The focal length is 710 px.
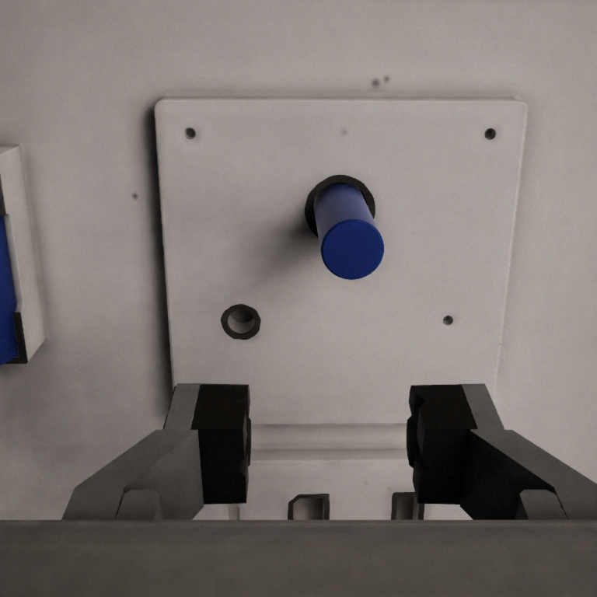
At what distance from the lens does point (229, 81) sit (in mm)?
216

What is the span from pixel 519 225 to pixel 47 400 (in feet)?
0.573

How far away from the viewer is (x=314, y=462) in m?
0.255

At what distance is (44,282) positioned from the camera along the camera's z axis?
0.781ft

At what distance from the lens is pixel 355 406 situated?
0.247 m

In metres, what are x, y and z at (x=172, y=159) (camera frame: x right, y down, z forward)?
(-0.038, -0.042, 0.215)

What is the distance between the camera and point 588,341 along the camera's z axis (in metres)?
0.250

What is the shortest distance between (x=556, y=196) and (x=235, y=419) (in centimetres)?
14.9

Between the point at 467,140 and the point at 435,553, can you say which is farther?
the point at 467,140

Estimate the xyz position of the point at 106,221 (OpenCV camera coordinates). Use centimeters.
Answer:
(-6.2, -2.5, 23.1)

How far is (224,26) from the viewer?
0.690ft

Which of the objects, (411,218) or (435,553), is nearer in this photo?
(435,553)

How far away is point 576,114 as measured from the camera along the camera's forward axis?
22.1 centimetres

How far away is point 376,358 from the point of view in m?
0.241

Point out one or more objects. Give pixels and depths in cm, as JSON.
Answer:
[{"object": "blue cylinder", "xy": [344, 239], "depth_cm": 18.2}]

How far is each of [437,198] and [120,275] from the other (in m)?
0.107
